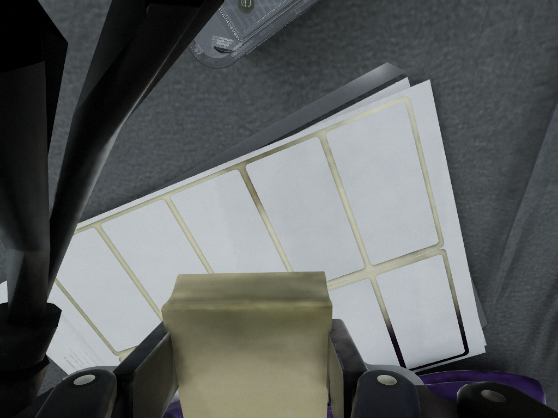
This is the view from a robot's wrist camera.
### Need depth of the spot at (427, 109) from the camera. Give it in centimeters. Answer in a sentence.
I'd estimate 17.8 cm.

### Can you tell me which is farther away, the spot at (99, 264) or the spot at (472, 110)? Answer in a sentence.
The spot at (99, 264) sits farther back.

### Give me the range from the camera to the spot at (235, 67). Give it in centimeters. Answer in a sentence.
It's 17.4 cm away.

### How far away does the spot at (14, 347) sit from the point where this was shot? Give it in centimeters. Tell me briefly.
Close to 4.0 cm.

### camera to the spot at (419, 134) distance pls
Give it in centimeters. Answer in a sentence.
It's 18.4 cm away.

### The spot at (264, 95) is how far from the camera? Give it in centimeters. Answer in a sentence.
The depth is 18.0 cm.

